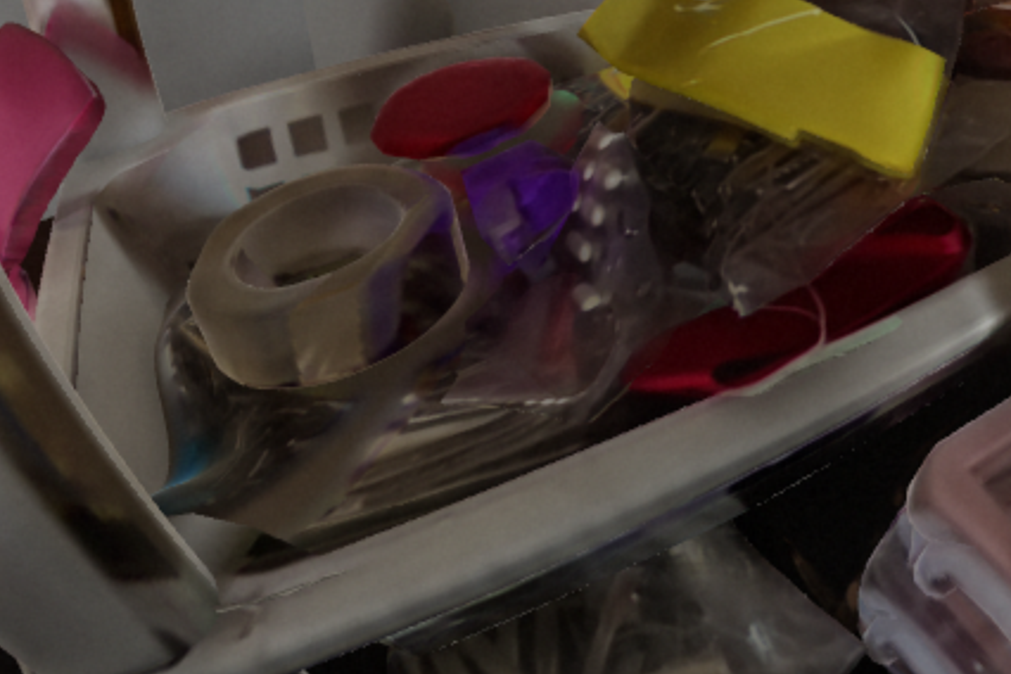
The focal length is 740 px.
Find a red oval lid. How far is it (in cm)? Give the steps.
Location: (516, 88)
Opposite edges: (373, 139), (550, 80)
Size in the image = sqrt((550 - 373)^2 + (139 - 80)^2) = 187 px
True size ≈ 5.4 cm
Distance = focal length * true size / size in the image = 740 * 5.4 / 187 = 21.4 cm
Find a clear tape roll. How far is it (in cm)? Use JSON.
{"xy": [352, 304], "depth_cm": 13.2}
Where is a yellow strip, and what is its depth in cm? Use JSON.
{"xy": [779, 74], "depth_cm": 17.3}
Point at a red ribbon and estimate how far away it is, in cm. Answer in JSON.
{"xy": [741, 347], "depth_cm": 13.6}
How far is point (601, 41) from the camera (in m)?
0.185
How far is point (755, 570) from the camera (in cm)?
17.2
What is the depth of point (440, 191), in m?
0.161
